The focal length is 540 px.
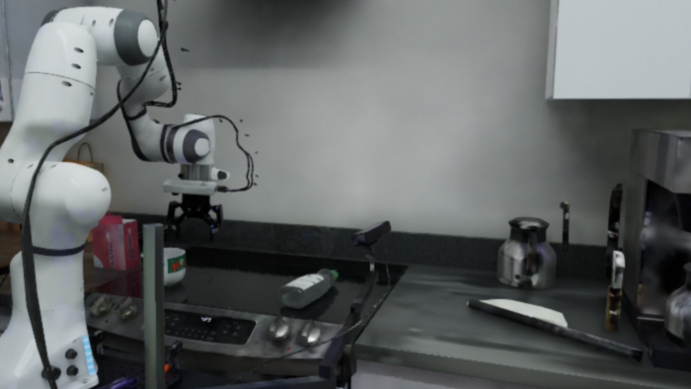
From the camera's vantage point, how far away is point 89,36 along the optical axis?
0.942 meters

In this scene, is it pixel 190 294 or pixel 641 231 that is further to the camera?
pixel 190 294

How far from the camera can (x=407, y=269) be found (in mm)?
1729

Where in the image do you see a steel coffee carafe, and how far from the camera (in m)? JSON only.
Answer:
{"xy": [518, 271], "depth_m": 1.512}

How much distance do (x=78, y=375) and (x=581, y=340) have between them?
0.997 meters

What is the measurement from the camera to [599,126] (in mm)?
1562

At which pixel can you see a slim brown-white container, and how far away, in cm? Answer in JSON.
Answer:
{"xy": [613, 308], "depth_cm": 121.9}

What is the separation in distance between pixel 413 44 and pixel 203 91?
773mm

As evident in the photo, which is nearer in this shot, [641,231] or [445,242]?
[641,231]

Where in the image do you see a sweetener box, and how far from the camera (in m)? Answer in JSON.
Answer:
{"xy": [110, 238], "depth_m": 1.685}

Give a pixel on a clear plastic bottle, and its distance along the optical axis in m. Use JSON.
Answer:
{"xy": [308, 285], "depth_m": 1.366}

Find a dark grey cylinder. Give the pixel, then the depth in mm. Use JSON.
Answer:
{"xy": [511, 317], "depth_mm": 1275}

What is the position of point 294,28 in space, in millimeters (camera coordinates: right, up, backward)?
(-171, 558, -1798)

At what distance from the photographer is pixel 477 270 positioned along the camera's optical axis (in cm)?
169.7

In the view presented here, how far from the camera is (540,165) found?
1627 mm

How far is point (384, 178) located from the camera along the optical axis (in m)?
1.782

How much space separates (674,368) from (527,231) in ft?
1.778

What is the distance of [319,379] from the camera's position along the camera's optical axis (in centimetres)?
90.3

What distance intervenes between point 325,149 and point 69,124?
1006 mm

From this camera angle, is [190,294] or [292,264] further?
[292,264]

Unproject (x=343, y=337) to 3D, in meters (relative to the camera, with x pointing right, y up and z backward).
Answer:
(-0.005, -0.268, -1.010)

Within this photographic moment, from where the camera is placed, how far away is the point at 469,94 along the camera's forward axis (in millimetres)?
1659
